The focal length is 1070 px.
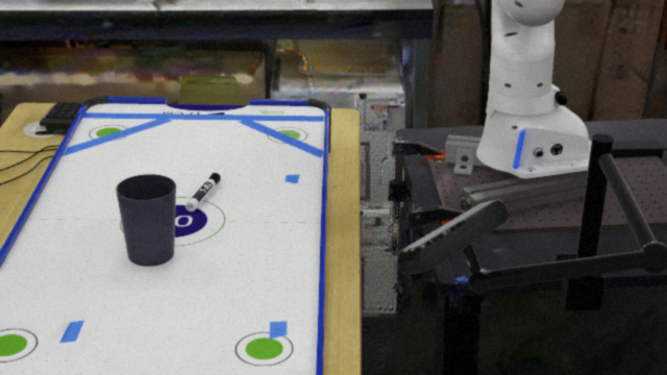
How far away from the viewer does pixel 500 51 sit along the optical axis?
186.7 cm

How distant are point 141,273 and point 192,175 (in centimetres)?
33.5

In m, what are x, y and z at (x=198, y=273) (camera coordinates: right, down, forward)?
(-0.202, 0.128, 1.604)

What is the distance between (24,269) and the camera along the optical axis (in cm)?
160.9

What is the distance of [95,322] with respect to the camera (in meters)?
1.485

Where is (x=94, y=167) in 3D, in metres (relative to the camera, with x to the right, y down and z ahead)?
(-0.429, -0.036, 1.925)

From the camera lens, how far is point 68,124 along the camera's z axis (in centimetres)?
224.7

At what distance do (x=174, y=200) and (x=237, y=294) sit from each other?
17.2cm

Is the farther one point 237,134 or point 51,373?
point 237,134

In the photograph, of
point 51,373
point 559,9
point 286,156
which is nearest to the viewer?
point 51,373

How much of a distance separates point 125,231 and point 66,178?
1.088ft

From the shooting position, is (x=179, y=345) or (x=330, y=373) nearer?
(x=179, y=345)

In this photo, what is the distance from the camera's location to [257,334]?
1463 millimetres

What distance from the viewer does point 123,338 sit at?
1453mm

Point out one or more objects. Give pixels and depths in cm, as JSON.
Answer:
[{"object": "black cup", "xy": [141, 217], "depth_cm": 157.2}]

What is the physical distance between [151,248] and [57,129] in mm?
753

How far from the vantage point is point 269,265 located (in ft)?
5.341

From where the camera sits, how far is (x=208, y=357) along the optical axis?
1.415 m
